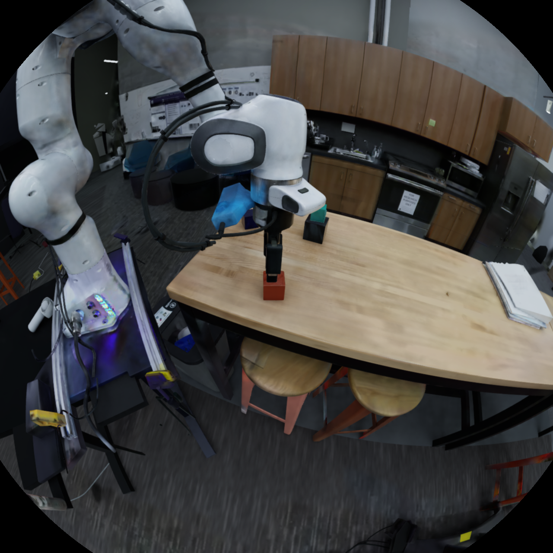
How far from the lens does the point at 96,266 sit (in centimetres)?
37.8

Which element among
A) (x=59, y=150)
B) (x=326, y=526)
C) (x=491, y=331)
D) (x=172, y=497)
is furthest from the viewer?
(x=172, y=497)

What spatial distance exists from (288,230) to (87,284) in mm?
625

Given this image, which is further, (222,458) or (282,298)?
(222,458)

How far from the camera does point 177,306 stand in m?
1.066

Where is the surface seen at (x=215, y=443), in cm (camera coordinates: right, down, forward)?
(-34.6, 95.2, 103.1)

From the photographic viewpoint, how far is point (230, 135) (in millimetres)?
261

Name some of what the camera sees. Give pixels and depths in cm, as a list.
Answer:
- black cube (319, 232): 69.7 cm
- hand controller (47, 310): 41.1 cm
- stool (396, 398): 63.4 cm

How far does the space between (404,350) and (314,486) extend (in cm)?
107.1

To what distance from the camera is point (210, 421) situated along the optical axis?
1.126m

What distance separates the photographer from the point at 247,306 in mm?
527

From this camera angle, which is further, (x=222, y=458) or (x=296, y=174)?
(x=222, y=458)

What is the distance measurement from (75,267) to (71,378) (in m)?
0.245

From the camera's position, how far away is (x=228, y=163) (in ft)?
0.949

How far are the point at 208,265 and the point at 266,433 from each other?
3.476ft

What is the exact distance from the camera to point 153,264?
6.834 ft

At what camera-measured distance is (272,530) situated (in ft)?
2.167

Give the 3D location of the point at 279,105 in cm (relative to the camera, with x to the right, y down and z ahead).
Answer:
(0.4, -23.3, 25.2)
